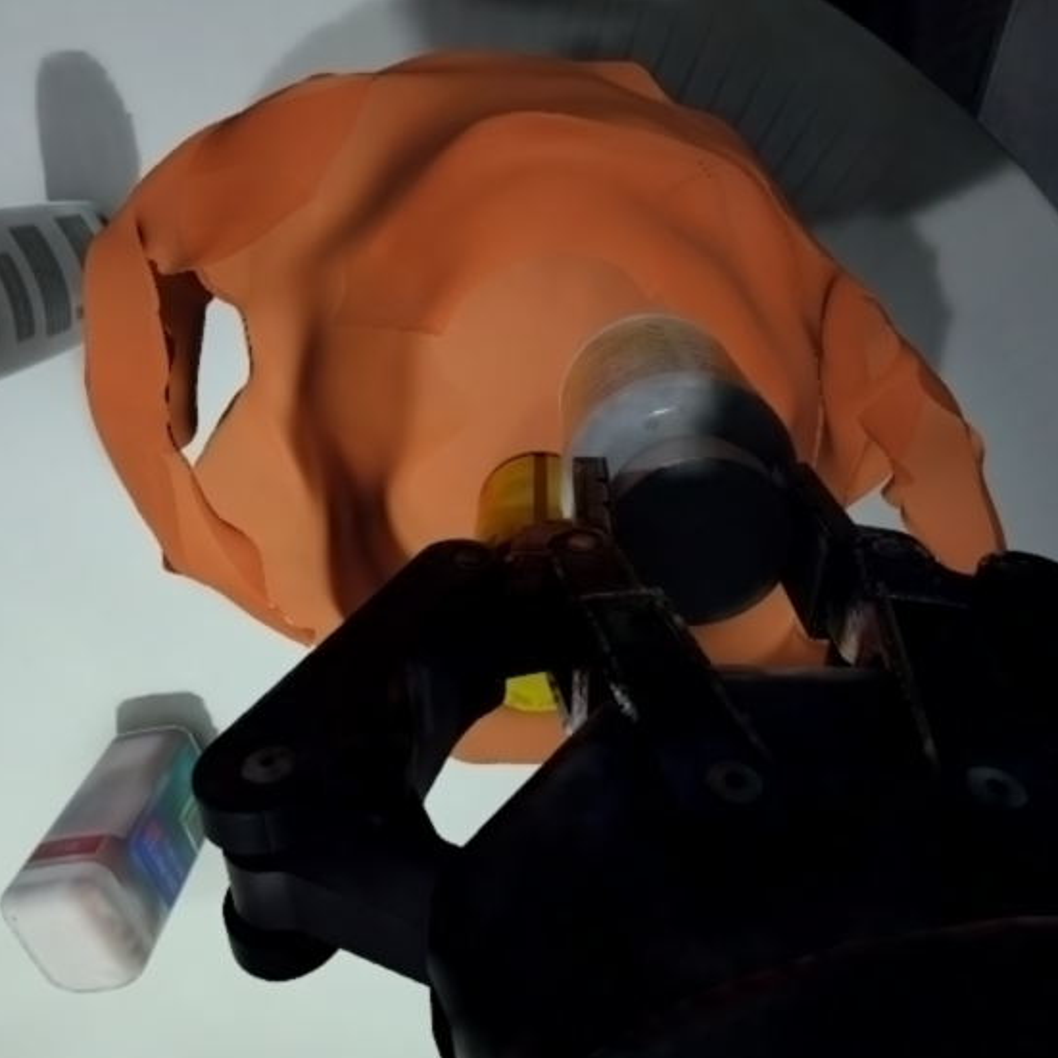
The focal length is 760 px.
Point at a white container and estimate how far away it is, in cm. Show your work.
Position in the image: (125, 882)
Opposite edges: (58, 814), (178, 899)
Size in the image = √((178 − 58)² + (899 − 814)²) = 147 px
Real size ≈ 6.3 cm
Distance = focal length × real size / size in the image = 760 × 6.3 / 147 = 32.6 cm
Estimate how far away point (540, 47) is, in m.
0.250
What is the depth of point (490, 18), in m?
0.247
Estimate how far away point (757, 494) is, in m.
0.150
